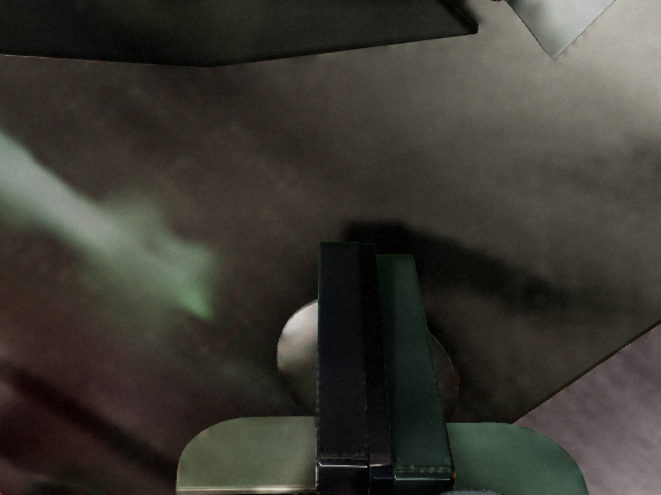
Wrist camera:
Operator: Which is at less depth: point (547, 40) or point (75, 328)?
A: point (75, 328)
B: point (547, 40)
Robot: B: point (547, 40)
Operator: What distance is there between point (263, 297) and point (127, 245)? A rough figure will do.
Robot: 2 cm
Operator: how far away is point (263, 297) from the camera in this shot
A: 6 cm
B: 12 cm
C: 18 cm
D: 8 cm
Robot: B: 12 cm
